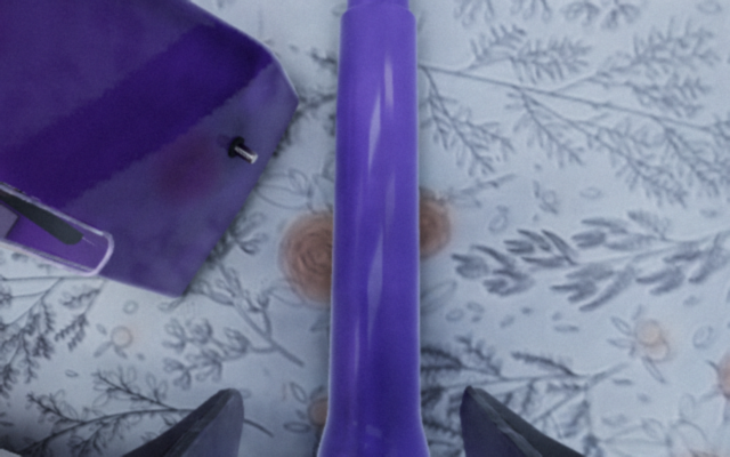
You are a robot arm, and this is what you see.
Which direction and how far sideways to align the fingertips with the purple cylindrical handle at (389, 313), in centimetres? About 1.3 centimetres to the right.
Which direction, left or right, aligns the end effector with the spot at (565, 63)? Confirmed: right.
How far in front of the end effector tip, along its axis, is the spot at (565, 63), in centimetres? Close to 13.2 centimetres.
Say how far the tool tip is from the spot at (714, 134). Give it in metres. Estimated at 0.184 metres.
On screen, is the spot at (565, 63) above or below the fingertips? In the shot, the spot at (565, 63) is above the fingertips.
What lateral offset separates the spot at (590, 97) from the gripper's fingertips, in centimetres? My estimate is 10.0 centimetres to the right.
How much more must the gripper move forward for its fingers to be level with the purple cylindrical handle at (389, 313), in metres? 0.044 metres.
